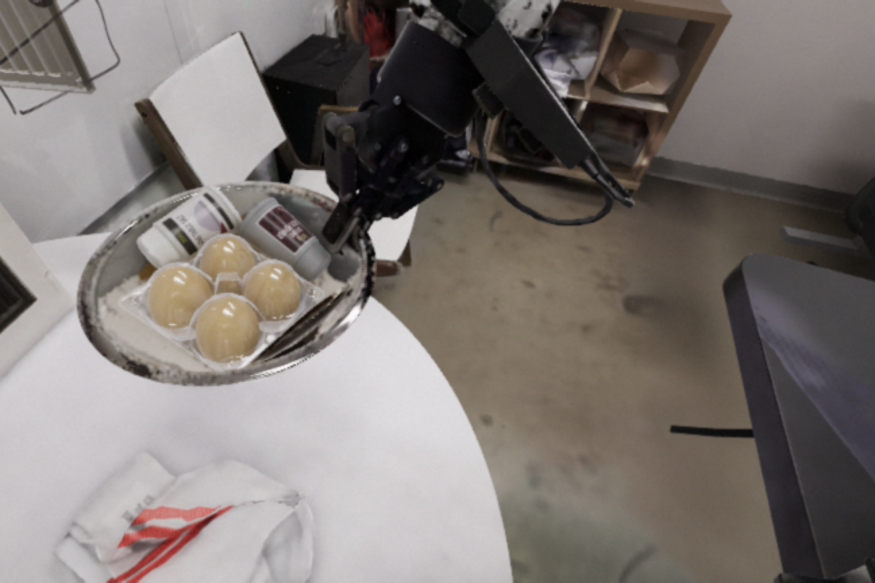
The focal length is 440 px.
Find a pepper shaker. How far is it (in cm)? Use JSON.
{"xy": [265, 232], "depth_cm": 34.6}
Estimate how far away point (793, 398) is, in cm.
20.6
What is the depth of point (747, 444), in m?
1.325
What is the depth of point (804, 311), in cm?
24.6
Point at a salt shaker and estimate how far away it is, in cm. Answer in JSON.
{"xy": [174, 235], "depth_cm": 32.1}
